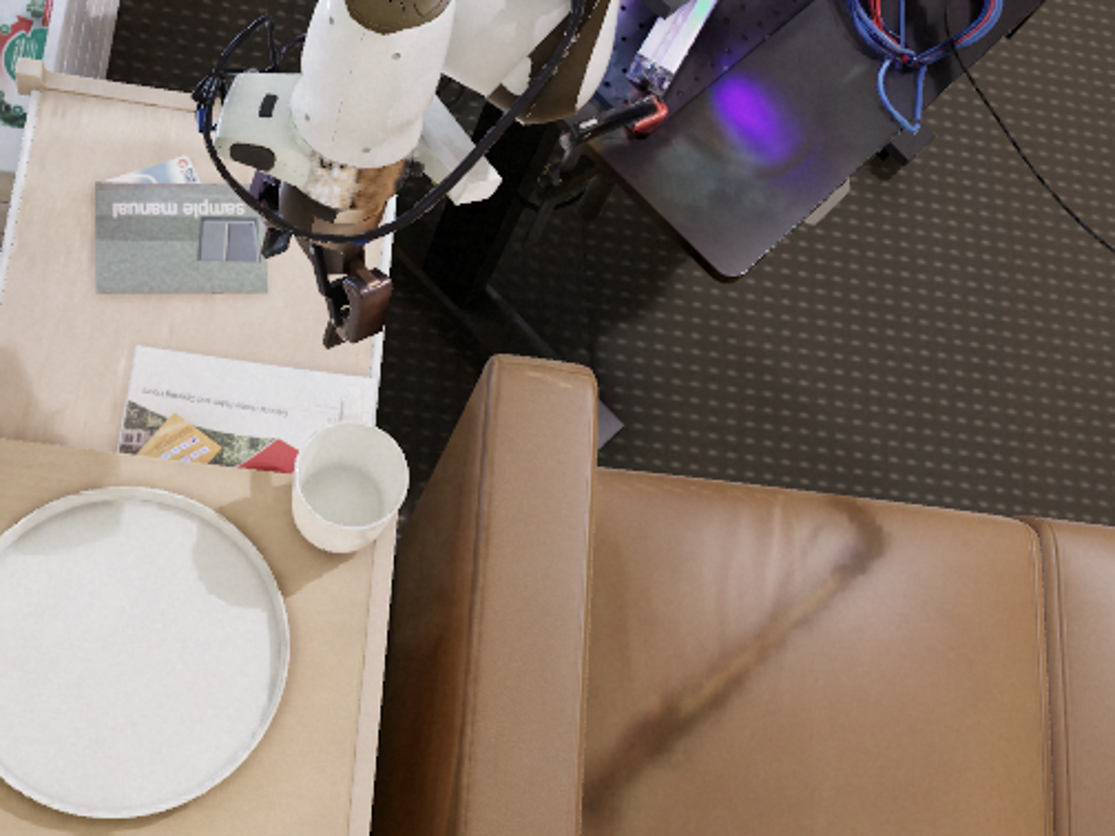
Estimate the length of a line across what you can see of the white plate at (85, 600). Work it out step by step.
True size ≈ 26.6 cm
Edges: (118, 486), (118, 817)
Apparent size = 817 - 486 = 331 px
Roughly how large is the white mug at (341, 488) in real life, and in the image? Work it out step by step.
True size ≈ 11.0 cm
Edges: (307, 537), (383, 431)
Apparent size = sqrt((383 - 307)^2 + (537 - 431)^2) = 130 px
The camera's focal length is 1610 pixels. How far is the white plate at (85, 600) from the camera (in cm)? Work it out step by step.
Depth = focal length * true size / apparent size = 1610 * 26.6 / 331 = 129.4 cm
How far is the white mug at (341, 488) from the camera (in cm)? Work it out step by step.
Depth = focal length * true size / apparent size = 1610 * 11.0 / 130 = 136.2 cm
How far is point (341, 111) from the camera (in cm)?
100.2
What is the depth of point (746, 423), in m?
2.289
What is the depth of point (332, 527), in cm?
126.2
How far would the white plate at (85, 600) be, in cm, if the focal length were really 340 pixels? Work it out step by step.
Depth = focal length * true size / apparent size = 340 * 26.6 / 331 = 27.3 cm
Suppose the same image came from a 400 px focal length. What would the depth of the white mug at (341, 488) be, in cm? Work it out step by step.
Depth = focal length * true size / apparent size = 400 * 11.0 / 130 = 33.8 cm
